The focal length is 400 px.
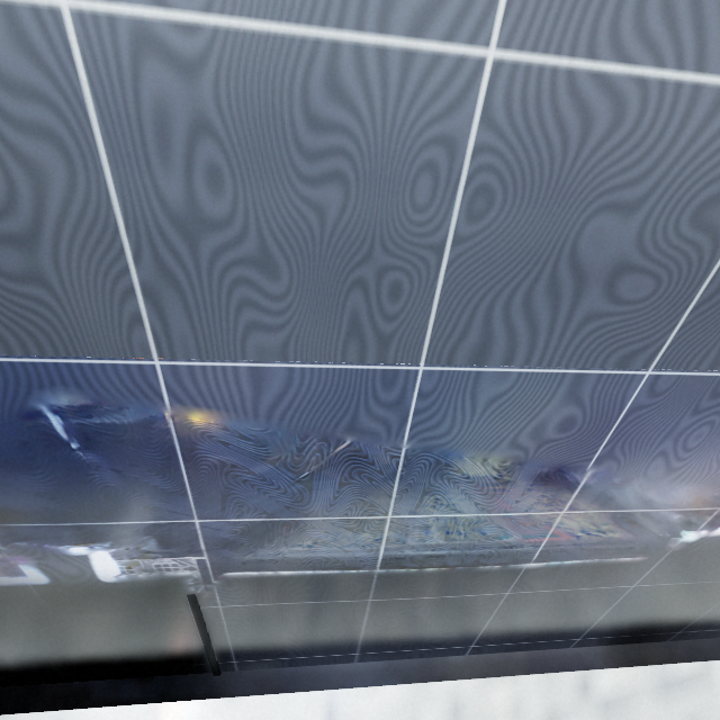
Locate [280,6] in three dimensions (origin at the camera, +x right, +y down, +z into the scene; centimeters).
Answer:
(-8.2, -36.6, 41.3)

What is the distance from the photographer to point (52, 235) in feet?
1.729

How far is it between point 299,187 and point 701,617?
2.150m

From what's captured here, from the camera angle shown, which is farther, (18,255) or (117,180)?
(18,255)

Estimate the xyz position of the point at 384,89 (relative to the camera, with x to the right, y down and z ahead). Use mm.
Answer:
(28, -314, 463)

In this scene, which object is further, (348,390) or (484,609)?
(484,609)

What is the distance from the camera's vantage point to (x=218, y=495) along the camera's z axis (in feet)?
2.857

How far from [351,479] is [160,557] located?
1.771ft

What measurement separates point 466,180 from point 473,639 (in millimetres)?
1639

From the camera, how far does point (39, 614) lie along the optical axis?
1115mm

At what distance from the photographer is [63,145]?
1.539ft

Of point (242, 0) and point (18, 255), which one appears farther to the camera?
point (18, 255)

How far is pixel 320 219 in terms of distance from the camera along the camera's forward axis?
0.544 m

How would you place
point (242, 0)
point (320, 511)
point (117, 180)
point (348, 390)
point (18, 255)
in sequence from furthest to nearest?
point (320, 511)
point (348, 390)
point (18, 255)
point (117, 180)
point (242, 0)

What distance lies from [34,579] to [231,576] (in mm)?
478

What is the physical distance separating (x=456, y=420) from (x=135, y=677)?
1.582 meters

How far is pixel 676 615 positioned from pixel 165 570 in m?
1.845

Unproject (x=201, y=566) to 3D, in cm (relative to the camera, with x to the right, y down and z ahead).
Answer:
(-40.9, 53.4, 103.3)

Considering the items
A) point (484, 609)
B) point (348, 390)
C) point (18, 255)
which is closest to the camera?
point (18, 255)

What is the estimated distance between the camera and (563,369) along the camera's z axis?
2.432 feet

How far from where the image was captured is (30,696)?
4.534 ft

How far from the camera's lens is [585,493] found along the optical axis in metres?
0.983

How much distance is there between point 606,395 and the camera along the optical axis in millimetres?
790
